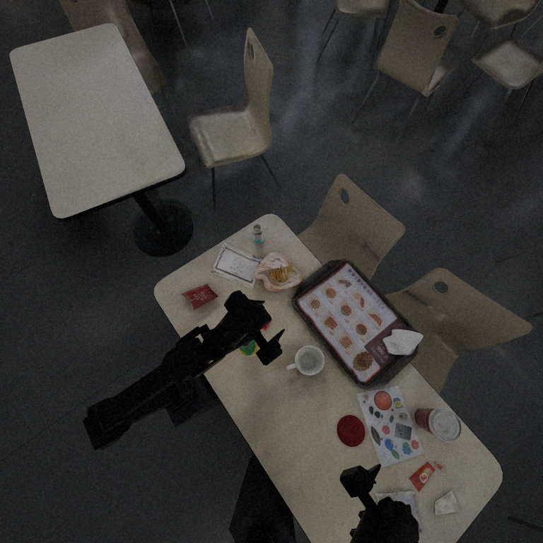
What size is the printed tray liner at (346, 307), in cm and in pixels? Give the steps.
True size ≈ 36.4 cm
Edges: (323, 279), (389, 361)
Size in pixels = √((389 − 323)² + (361 − 279)²) = 105 px
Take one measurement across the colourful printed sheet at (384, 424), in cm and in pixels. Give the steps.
True size ≈ 14.1 cm
Edges: (369, 430), (409, 416)
Size in pixels = √((409 − 369)² + (430 − 416)²) = 42 px
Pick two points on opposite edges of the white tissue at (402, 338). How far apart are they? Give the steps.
True size ≈ 8.6 cm
Edges: (401, 354), (403, 329)
Size in pixels = √((403 − 401)² + (354 − 329)²) = 25 px
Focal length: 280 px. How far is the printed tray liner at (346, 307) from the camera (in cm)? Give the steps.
Distance from the camera = focal length × true size ÷ size in pixels = 280 × 36.4 ÷ 105 = 97.1 cm
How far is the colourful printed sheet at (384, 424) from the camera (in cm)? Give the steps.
Distance from the camera = focal length × true size ÷ size in pixels = 280 × 14.1 ÷ 42 = 94.0 cm
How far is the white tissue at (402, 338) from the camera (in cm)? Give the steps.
Distance from the camera = focal length × true size ÷ size in pixels = 280 × 8.6 ÷ 25 = 96.3 cm
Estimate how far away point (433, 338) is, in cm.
128.6
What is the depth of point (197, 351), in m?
0.541
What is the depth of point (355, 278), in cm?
106.6
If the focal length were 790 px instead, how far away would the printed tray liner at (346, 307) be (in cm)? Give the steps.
Distance from the camera = focal length × true size ÷ size in pixels = 790 × 36.4 ÷ 105 = 273.9 cm
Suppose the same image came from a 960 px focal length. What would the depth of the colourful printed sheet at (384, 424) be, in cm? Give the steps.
Distance from the camera = focal length × true size ÷ size in pixels = 960 × 14.1 ÷ 42 = 322.3 cm
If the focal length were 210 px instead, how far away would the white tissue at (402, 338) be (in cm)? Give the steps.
Distance from the camera = focal length × true size ÷ size in pixels = 210 × 8.6 ÷ 25 = 72.2 cm
